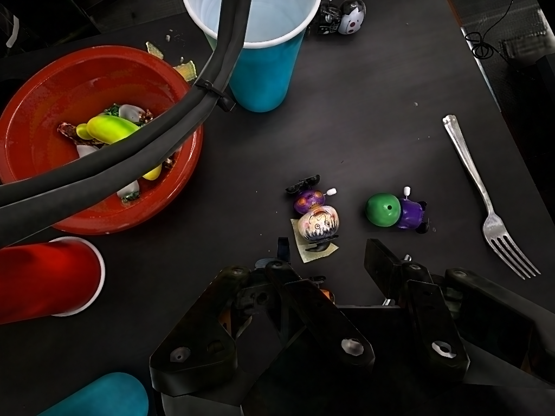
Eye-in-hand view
The camera sees the red cup at (69, 285) at a depth of 22 centimeters.
The camera depth at the fork at (495, 227) is 27 centimeters.
As for pixel (503, 328) and pixel (372, 236), the farther away is pixel (372, 236).
